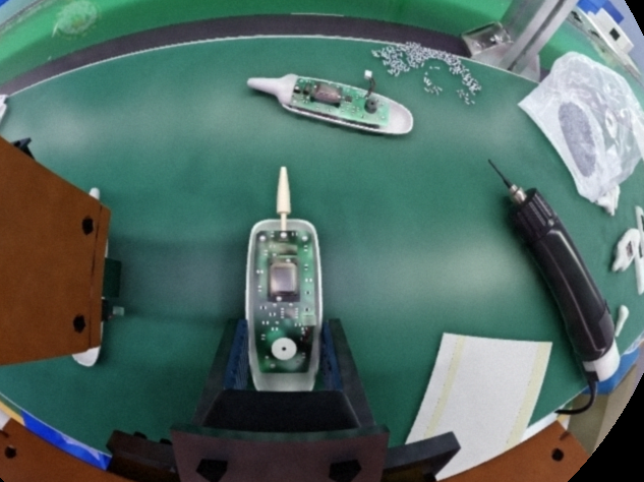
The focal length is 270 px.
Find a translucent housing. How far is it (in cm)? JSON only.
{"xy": [292, 330], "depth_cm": 11.6}
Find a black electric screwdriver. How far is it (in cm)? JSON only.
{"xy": [566, 278], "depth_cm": 11.4}
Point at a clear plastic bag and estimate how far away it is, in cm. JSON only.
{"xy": [574, 126], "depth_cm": 14.9}
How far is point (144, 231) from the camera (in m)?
0.159
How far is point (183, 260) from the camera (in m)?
0.153
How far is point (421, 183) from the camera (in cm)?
16.7
